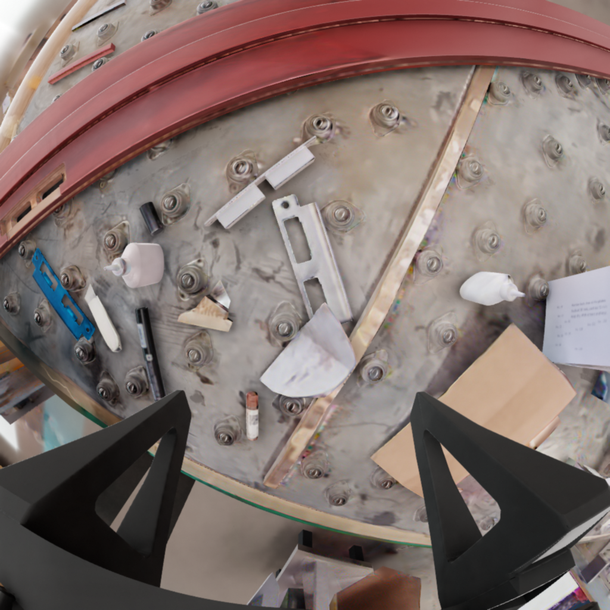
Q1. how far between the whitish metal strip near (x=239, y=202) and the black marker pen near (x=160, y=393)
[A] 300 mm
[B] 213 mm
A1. B

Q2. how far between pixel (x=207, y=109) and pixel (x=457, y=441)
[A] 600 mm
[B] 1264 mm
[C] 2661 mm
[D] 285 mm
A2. D

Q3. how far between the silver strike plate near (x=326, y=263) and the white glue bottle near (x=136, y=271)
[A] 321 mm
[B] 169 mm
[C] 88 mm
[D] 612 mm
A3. B

